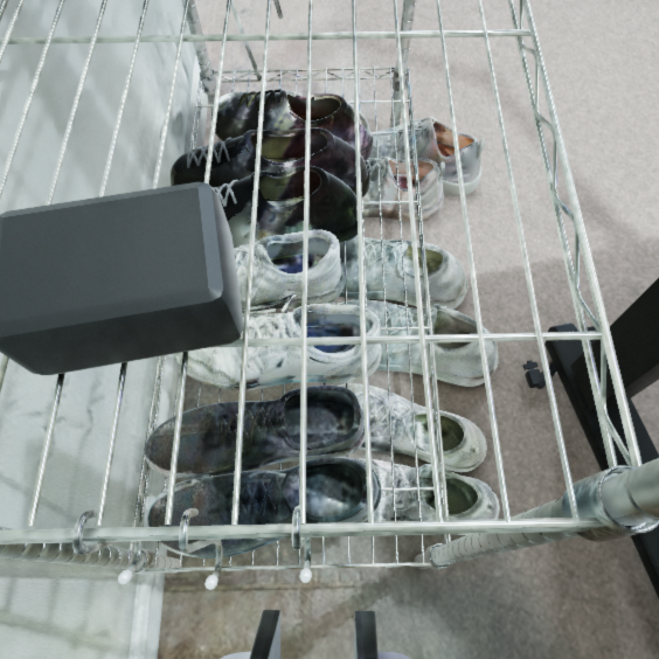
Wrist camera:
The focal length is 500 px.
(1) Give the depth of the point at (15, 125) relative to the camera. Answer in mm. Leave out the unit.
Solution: 487
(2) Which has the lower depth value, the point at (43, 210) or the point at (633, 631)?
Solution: point at (43, 210)
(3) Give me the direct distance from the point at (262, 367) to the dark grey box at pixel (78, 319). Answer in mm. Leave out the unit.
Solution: 446
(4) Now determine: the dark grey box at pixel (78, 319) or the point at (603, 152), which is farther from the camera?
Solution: point at (603, 152)
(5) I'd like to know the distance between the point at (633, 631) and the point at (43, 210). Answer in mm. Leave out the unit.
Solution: 862
